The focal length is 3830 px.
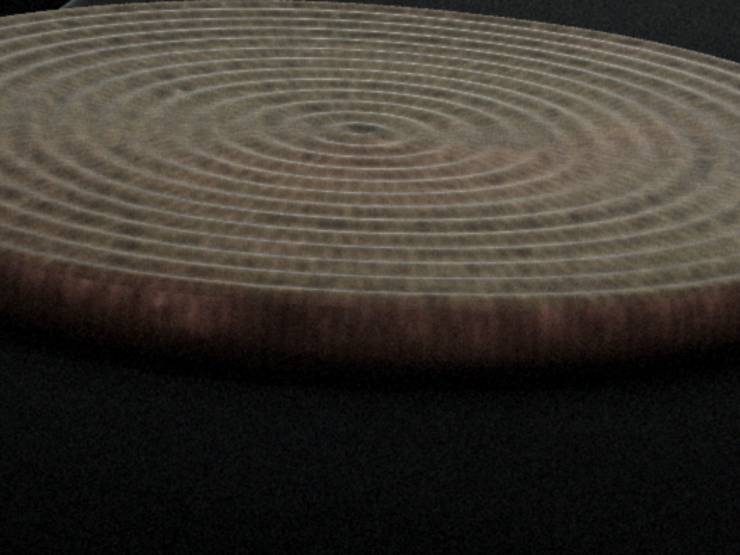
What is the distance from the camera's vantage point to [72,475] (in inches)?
16.77

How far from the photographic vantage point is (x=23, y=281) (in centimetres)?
46.6

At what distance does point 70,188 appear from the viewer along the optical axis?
0.50m

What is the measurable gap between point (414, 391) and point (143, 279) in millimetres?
35

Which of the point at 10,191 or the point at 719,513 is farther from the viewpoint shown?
the point at 10,191

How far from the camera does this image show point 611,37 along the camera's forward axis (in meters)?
0.59

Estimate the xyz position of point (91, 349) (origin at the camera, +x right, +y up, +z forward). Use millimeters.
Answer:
(-34, -9, 469)

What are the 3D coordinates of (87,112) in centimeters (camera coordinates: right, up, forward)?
(-3.9, 2.3, 53.4)

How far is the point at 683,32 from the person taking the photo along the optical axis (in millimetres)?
647

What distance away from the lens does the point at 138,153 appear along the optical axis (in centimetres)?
51.4

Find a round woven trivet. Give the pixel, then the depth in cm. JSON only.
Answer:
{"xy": [105, 156], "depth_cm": 51.3}

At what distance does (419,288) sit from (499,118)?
84mm

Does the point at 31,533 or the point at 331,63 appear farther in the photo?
the point at 331,63

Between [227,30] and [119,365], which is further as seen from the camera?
[227,30]

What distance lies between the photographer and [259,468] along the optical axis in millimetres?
431

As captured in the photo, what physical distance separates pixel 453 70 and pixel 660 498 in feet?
0.49

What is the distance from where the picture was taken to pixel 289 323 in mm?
457

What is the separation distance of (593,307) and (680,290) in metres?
0.01
